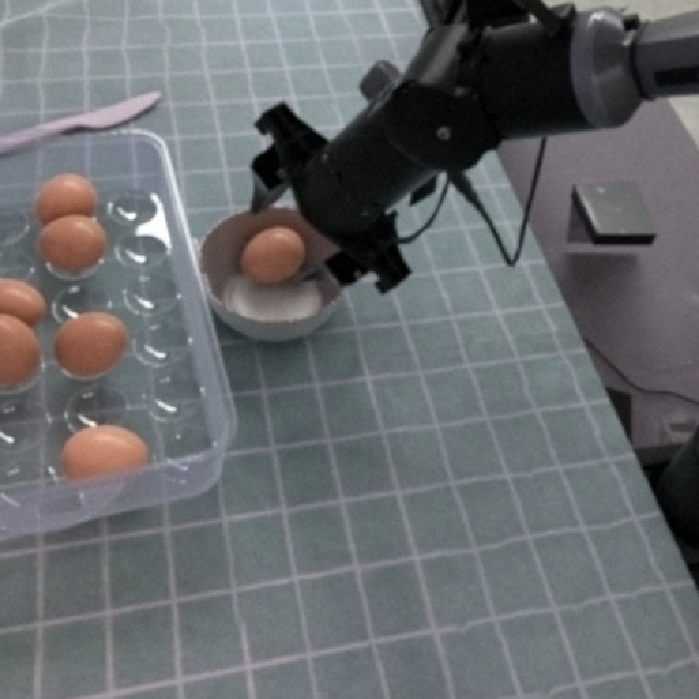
- the brown egg at (275,263) observed depth: 69.9 cm.
- the brown egg at (275,263) aperture needed: 5.1 cm.
